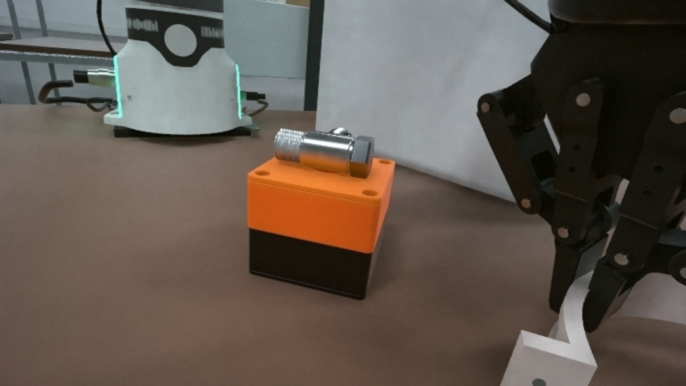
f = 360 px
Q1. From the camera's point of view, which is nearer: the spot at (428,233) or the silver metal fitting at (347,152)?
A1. the silver metal fitting at (347,152)

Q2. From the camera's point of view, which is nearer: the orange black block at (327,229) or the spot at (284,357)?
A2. the spot at (284,357)

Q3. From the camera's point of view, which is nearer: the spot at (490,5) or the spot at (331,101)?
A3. the spot at (490,5)

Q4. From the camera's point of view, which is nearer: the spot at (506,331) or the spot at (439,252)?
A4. the spot at (506,331)

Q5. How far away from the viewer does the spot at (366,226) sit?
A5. 0.187 m

